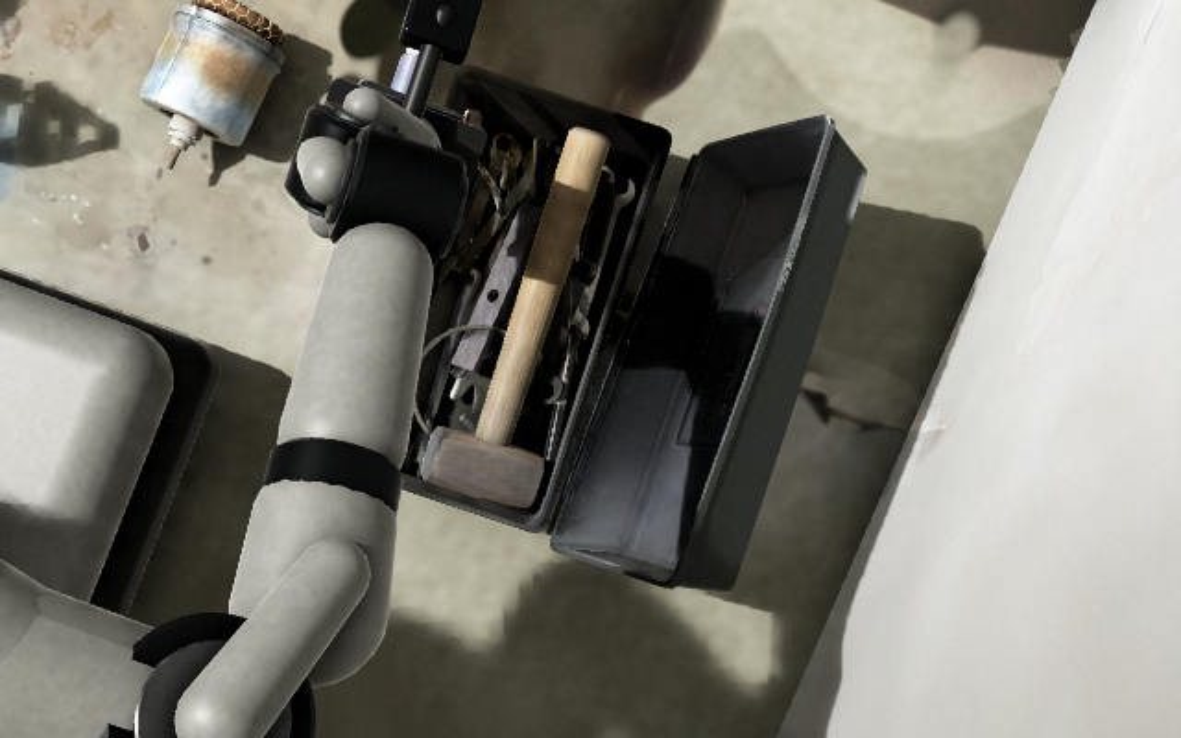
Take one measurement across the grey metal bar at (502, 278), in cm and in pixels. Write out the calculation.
True span ≈ 10.4 cm
Endpoints: (483, 324), (535, 206)
Apparent span = √((535 − 483)² + (324 − 206)²) = 129 px
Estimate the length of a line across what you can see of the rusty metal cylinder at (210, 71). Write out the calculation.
True span ≈ 12.7 cm
Endpoints: (172, 145), (245, 5)
Apparent span = √((245 − 172)² + (145 − 5)²) = 158 px
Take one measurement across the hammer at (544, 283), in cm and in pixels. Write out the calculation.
True span ≈ 29.6 cm
Endpoints: (473, 495), (595, 131)
Apparent span = √((595 − 473)² + (495 − 131)²) = 384 px
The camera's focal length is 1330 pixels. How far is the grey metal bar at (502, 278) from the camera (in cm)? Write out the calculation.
Depth = focal length × true span ÷ apparent span = 1330 × 10.4 ÷ 129 = 107.2 cm
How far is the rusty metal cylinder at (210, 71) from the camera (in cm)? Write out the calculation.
Depth = focal length × true span ÷ apparent span = 1330 × 12.7 ÷ 158 = 106.9 cm
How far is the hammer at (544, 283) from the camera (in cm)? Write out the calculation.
Depth = focal length × true span ÷ apparent span = 1330 × 29.6 ÷ 384 = 102.5 cm
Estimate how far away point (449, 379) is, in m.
1.103
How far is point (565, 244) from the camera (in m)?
1.029
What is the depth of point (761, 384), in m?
0.882
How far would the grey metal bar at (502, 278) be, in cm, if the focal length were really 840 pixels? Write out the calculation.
Depth = focal length × true span ÷ apparent span = 840 × 10.4 ÷ 129 = 67.7 cm
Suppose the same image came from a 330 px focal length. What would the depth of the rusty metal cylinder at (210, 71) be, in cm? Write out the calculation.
Depth = focal length × true span ÷ apparent span = 330 × 12.7 ÷ 158 = 26.5 cm
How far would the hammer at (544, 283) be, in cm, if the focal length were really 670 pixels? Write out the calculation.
Depth = focal length × true span ÷ apparent span = 670 × 29.6 ÷ 384 = 51.6 cm
